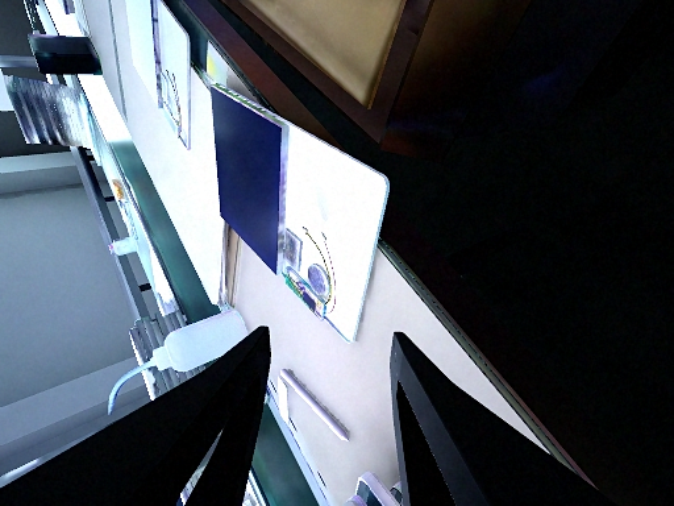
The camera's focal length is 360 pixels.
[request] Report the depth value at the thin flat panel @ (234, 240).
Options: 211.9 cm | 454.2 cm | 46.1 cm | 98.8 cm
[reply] 46.1 cm
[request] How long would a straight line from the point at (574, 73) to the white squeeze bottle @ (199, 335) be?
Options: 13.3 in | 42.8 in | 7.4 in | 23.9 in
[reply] 23.9 in
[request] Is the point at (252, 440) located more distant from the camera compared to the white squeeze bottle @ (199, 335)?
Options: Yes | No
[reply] No
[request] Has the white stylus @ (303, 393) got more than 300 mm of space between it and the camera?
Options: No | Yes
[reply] Yes
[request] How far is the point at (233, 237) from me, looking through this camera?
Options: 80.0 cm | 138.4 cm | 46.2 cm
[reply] 46.2 cm
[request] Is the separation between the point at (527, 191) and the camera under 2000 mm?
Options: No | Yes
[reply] Yes
